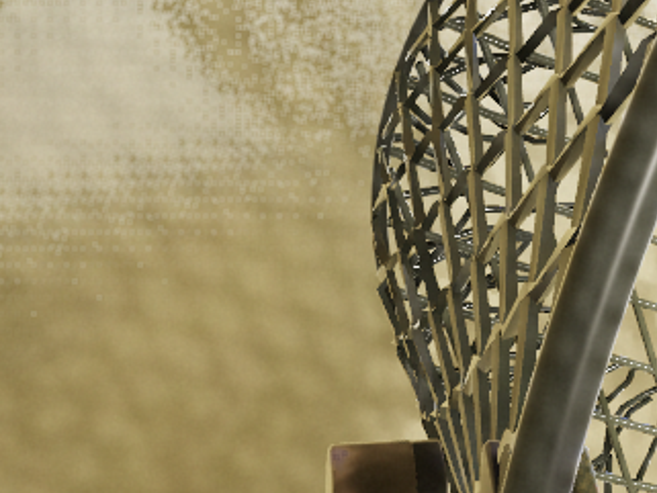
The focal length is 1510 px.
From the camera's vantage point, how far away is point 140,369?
270 millimetres

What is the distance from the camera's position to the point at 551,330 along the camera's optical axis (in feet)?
0.238

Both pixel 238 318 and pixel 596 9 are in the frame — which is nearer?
pixel 596 9

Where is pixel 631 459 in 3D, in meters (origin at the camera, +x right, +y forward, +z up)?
(0.060, 0.295, -0.042)

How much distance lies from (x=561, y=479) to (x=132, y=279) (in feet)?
0.643

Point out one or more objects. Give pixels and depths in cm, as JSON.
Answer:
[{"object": "black mesh basket", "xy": [606, 275], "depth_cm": 7.1}]

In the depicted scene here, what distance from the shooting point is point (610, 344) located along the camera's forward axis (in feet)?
0.236

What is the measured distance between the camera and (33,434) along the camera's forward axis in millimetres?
271

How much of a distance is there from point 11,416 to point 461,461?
0.154m

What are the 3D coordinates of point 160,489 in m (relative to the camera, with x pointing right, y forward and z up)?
(-0.031, 0.279, -0.045)

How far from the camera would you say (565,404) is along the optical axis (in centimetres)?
7.2

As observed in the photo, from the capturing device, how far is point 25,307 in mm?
262

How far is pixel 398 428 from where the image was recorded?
0.283 m

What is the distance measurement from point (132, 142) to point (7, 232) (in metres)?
0.026

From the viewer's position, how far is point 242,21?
0.821 feet

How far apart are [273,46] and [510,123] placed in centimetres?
13.5
